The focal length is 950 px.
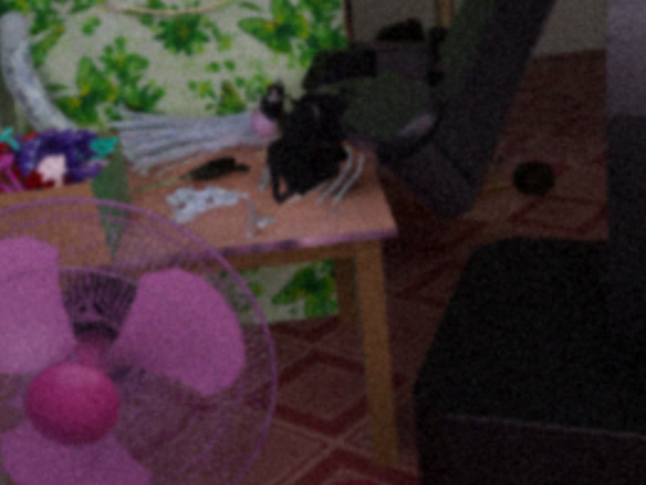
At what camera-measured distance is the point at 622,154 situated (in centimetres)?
134.4

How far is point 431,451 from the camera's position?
4.609ft

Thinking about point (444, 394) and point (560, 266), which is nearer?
point (444, 394)

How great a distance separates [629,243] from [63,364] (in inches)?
31.81

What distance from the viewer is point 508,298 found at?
162.3 centimetres

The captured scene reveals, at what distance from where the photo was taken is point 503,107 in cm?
96.4

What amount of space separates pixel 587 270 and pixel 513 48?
2.569ft

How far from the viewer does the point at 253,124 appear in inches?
70.64

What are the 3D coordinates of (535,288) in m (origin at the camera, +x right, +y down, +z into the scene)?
(0.361, 0.075, 1.647)

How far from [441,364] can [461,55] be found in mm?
606

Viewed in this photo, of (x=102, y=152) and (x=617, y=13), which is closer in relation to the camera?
(x=617, y=13)

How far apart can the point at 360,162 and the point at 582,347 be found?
519mm

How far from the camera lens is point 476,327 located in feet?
5.060

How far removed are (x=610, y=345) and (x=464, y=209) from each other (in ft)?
2.038

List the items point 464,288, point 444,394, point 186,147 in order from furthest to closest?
1. point 186,147
2. point 464,288
3. point 444,394

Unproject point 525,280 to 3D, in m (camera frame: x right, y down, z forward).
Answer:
(0.350, 0.064, 1.676)

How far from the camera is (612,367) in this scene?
55.20 inches

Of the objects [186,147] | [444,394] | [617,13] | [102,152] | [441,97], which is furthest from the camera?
[186,147]

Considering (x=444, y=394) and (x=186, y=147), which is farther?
(x=186, y=147)

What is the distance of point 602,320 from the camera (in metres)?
1.527

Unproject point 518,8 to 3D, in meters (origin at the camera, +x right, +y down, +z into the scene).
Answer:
(0.213, -0.253, 1.013)

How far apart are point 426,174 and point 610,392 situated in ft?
1.913

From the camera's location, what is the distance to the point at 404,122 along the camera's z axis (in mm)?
915
